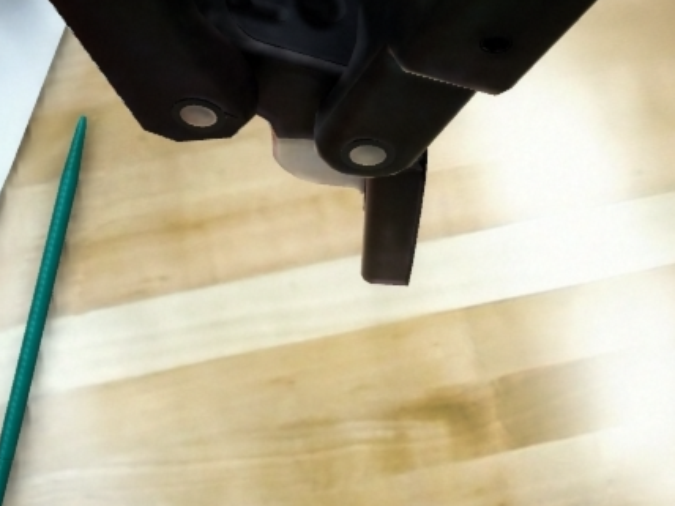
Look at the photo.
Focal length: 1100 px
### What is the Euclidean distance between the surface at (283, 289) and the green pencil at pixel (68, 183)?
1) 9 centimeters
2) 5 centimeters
1

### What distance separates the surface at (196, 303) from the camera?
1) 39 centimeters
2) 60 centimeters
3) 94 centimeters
1

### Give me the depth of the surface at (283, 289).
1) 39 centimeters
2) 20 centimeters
1

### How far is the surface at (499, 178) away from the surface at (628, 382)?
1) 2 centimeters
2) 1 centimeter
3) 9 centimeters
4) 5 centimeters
3

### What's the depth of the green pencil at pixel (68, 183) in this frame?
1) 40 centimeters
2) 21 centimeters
1

